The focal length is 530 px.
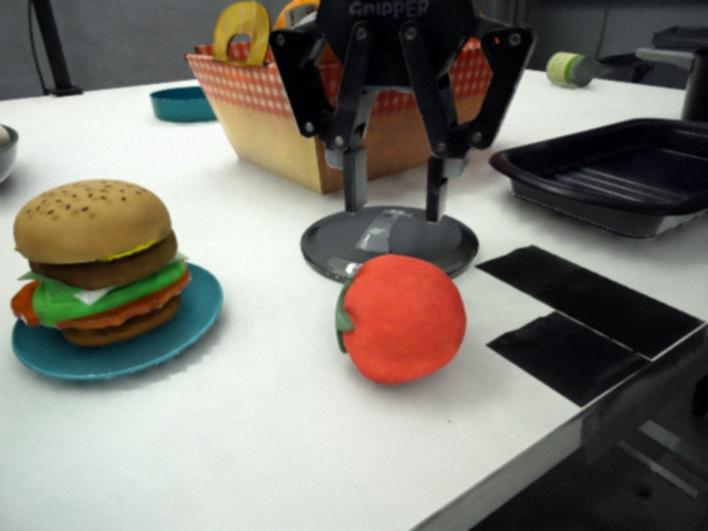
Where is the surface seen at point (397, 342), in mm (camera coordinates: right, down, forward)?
(16, 29, 199)

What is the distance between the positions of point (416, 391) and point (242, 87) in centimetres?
30.0

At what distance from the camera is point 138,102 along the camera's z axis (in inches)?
30.67

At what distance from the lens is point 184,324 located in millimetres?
259

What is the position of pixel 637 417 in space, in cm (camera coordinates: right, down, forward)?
(12.3, 6.6, 22.9)

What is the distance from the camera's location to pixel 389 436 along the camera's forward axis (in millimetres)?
196

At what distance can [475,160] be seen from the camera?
496 mm

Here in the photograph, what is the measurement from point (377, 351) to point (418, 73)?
142mm

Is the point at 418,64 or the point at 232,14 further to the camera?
the point at 232,14

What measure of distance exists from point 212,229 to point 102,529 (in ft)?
0.751

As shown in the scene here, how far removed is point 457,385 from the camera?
220mm

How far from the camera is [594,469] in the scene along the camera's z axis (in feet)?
3.665

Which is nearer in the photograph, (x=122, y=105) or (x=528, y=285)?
(x=528, y=285)

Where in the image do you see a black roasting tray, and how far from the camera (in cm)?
(612,175), 44.0 cm

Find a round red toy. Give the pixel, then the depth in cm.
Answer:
[383,318], 20.0 cm

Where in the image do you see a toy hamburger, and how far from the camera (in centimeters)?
(118,260), 22.9 centimeters

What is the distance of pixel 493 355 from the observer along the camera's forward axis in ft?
0.779

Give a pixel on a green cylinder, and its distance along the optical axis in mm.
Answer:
(573, 72), 802 mm

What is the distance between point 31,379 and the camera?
228 mm

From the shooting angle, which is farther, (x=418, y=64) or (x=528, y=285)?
(x=528, y=285)

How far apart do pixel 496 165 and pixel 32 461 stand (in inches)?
13.09
